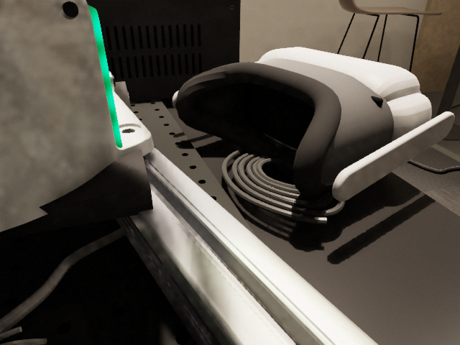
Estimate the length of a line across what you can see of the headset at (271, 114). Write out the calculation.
True span ≈ 21.2 cm
Opposite edges: (173, 95), (430, 146)
Span in pixels = sqrt((430 - 173)^2 + (146 - 95)^2) = 262 px
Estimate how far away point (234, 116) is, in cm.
36.3
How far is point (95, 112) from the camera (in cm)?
17.8
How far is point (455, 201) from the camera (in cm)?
162.4
